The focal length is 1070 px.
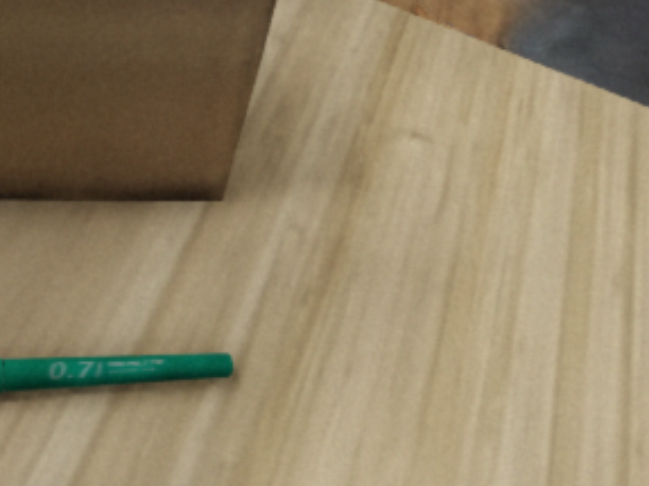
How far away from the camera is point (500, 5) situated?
77.9 centimetres

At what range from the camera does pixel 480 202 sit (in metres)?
0.486

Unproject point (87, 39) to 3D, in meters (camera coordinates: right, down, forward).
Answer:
(-0.079, -0.068, 0.365)

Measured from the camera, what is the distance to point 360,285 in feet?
1.402

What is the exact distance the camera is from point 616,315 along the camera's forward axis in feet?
1.503

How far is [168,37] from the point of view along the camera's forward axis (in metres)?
0.374

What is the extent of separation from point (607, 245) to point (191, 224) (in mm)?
195

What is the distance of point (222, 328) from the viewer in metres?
0.392

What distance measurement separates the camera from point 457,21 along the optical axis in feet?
2.450

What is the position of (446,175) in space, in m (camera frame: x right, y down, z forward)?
(0.056, -0.031, 0.493)

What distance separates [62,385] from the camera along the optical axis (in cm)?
34.9

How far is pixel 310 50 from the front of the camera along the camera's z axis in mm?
530

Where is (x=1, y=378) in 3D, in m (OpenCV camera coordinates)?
(-0.102, 0.043, 0.340)
